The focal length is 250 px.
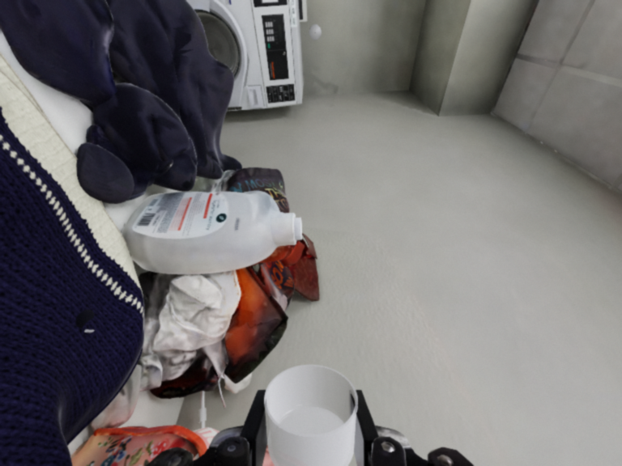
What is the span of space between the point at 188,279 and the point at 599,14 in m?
1.930

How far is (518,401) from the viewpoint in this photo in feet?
1.790

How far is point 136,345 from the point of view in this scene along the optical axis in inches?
13.44

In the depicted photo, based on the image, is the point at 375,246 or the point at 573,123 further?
the point at 573,123

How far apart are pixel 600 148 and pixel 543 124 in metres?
0.353

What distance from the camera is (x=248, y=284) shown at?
0.491 meters

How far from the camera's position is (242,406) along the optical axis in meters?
0.562

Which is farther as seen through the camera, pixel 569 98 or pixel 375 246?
pixel 569 98

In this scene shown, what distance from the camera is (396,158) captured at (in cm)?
138.3

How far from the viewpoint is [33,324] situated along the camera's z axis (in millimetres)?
247

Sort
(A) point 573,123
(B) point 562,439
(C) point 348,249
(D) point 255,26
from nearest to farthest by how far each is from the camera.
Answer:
1. (B) point 562,439
2. (C) point 348,249
3. (A) point 573,123
4. (D) point 255,26

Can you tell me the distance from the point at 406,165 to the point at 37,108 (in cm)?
133.4

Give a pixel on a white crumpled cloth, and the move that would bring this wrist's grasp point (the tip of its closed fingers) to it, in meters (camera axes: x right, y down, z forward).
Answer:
(215,301), offset (-0.158, 0.019, 0.282)

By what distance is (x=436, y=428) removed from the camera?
0.518 metres

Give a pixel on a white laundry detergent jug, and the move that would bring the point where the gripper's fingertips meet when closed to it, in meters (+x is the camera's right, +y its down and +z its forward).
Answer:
(249, 233), offset (-0.099, -0.094, 0.267)

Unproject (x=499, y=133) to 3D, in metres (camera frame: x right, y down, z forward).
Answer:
(1.168, -0.621, 1.572)

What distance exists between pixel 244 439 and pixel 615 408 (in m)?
0.840

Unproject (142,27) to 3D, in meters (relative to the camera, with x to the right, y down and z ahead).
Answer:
(-0.259, -0.317, 0.389)

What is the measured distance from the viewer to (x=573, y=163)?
124.3cm
